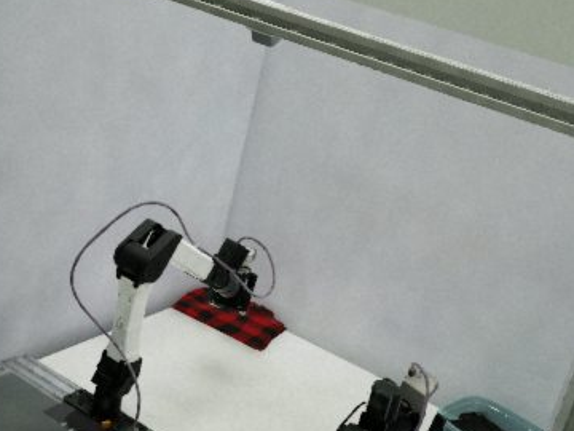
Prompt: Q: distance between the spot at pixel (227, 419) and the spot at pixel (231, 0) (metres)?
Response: 1.11 m

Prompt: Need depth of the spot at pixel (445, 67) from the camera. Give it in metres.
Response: 1.27 m

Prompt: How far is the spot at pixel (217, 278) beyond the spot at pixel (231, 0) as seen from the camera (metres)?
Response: 0.75 m

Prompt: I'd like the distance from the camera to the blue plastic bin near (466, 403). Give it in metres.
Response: 2.41 m

